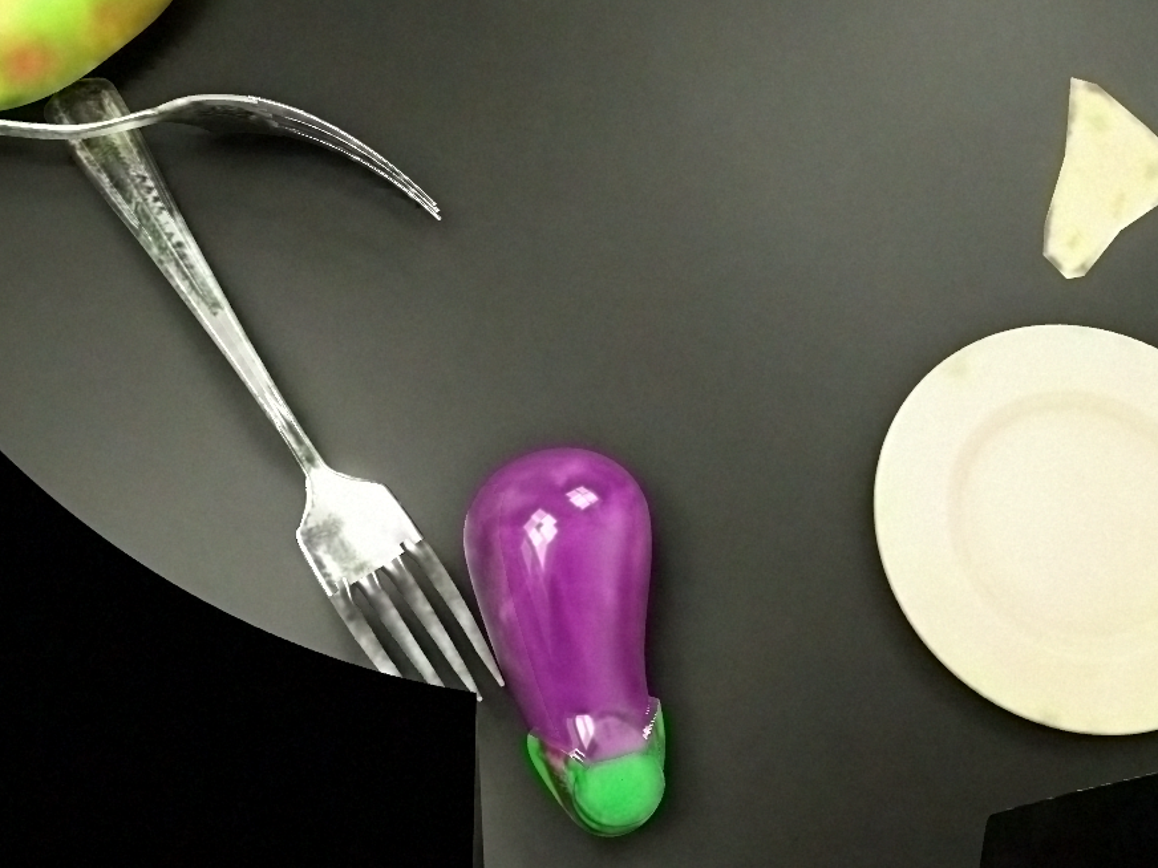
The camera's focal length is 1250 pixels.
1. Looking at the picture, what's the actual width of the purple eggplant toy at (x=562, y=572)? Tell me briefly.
About 31 mm across.
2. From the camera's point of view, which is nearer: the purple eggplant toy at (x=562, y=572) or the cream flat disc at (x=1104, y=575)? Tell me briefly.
The purple eggplant toy is closer to the camera.
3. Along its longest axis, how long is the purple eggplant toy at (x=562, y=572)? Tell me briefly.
I'd guess 75 mm.
